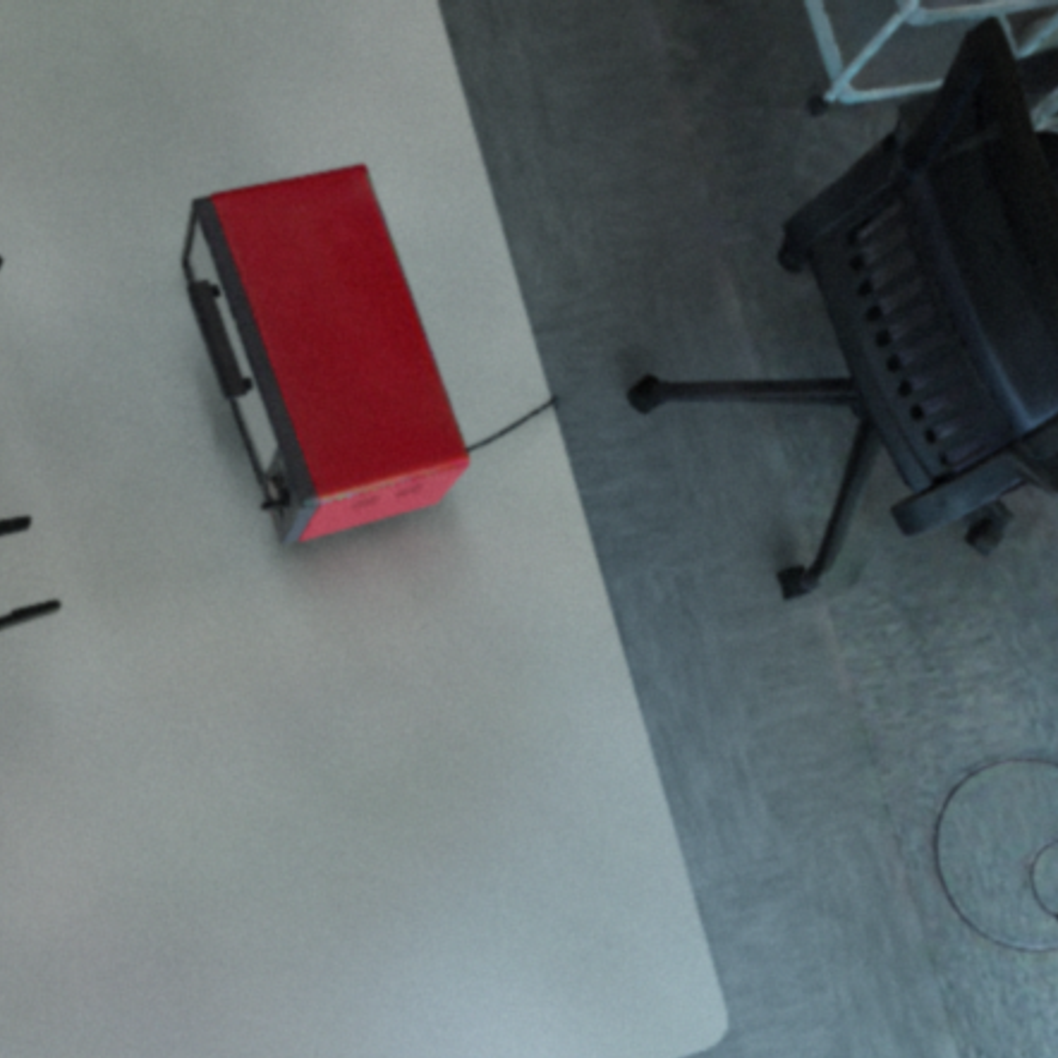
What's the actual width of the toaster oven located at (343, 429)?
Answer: 0.21 m
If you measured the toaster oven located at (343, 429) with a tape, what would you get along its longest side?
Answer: 0.36 m
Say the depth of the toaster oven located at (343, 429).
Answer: 1.77 m
